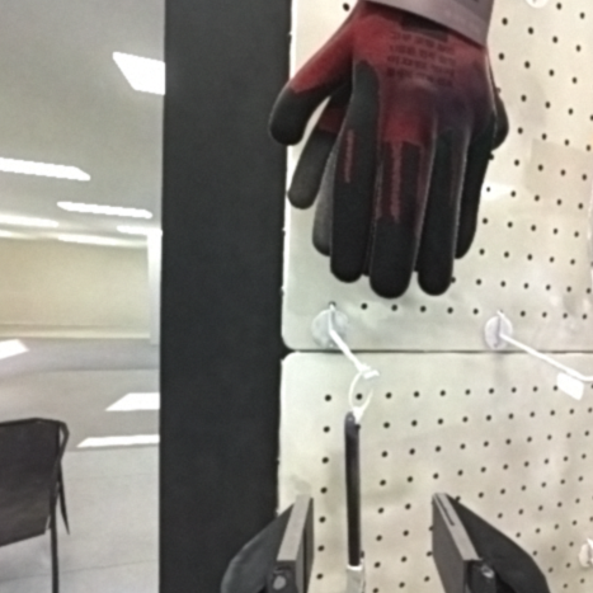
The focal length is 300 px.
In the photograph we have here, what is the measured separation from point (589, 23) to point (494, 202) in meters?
0.20

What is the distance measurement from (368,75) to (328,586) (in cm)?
40.0

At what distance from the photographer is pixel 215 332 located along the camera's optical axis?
11.45 inches

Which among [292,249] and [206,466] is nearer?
[292,249]

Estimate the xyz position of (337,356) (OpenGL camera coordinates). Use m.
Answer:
(0.039, -0.056, -0.256)

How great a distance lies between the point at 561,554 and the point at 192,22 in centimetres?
66.8

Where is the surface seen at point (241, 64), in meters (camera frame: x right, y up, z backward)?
(-0.038, 0.190, -0.287)

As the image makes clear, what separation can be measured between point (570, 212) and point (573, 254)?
0.04 meters

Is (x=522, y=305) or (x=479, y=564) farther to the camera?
(x=522, y=305)

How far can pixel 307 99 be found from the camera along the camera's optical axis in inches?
6.53

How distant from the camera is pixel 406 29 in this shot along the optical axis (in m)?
0.16

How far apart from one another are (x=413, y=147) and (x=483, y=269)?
0.18 meters

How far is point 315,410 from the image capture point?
0.26 metres

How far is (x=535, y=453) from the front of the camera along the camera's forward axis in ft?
0.90

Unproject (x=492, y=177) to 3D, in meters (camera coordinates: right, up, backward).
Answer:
(0.188, 0.110, -0.265)

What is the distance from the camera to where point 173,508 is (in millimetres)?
287

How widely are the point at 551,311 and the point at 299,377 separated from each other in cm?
27.6

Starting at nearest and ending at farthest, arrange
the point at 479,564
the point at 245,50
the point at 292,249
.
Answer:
1. the point at 479,564
2. the point at 292,249
3. the point at 245,50

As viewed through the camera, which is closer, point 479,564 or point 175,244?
point 479,564

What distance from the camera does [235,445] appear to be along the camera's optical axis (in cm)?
29.3

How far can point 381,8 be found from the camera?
0.17m

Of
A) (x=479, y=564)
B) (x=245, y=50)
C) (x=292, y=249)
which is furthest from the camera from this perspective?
(x=245, y=50)

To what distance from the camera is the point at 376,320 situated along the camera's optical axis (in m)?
0.26
